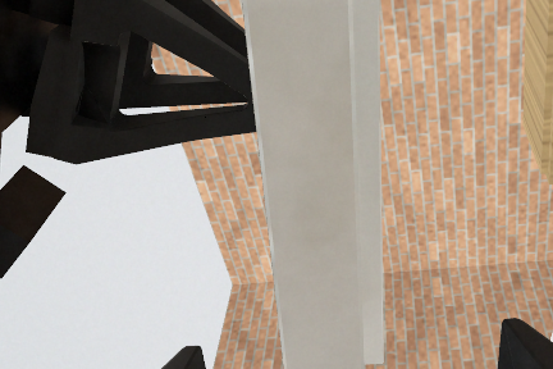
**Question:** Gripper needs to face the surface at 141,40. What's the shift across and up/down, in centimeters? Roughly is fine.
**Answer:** Move the gripper 8 centimetres to the left and 1 centimetre up.

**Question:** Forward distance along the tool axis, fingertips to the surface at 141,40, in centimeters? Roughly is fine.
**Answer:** Looks like 17 centimetres.

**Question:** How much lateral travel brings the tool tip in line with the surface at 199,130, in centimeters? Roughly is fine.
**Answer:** 5 centimetres to the left.

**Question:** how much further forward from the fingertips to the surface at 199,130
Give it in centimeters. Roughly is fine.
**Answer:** Around 12 centimetres forward.

